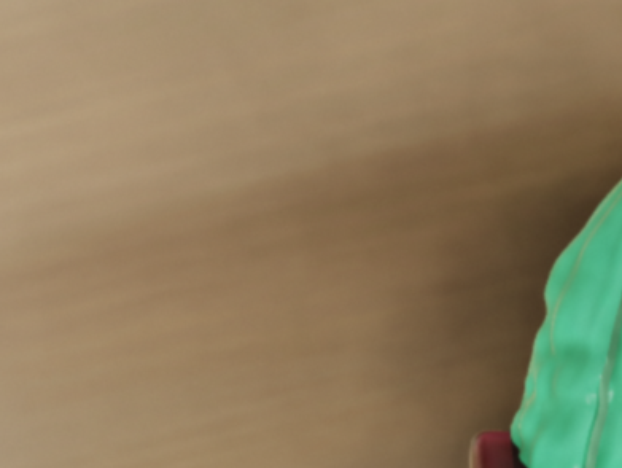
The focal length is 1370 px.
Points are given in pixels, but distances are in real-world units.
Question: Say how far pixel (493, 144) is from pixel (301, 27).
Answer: 1 inch

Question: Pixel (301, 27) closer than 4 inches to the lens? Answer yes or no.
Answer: no

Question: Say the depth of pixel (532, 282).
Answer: 7 inches

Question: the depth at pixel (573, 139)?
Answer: 7 inches

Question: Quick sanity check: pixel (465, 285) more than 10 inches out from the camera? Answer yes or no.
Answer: no

